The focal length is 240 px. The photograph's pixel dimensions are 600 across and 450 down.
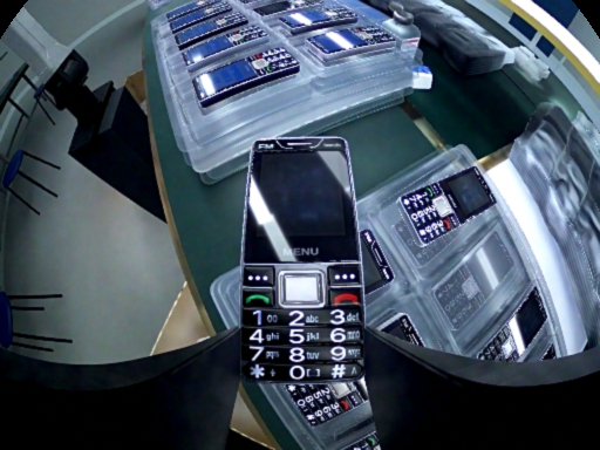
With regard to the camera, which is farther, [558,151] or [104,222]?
[104,222]

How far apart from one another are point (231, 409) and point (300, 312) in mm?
47

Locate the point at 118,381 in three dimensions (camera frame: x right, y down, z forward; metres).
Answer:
(-0.029, 0.025, 0.026)

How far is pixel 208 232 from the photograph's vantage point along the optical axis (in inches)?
10.45

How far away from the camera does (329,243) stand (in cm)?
10.1

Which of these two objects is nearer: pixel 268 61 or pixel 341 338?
pixel 341 338

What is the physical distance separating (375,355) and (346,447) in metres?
0.160

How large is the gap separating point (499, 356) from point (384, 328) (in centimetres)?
13.8

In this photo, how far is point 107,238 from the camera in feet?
3.544

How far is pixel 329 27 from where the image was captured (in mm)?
273

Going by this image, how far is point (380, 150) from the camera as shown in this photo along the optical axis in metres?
0.292

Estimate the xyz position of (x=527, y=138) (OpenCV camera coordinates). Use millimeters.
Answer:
(336, -127, 230)

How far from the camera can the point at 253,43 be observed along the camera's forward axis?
0.252 m

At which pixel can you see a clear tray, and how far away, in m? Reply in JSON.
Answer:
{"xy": [226, 115], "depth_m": 0.203}

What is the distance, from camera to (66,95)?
243 millimetres

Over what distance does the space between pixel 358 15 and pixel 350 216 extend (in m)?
0.363

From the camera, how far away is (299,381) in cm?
8.1

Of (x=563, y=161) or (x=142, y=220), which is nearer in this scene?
(x=563, y=161)
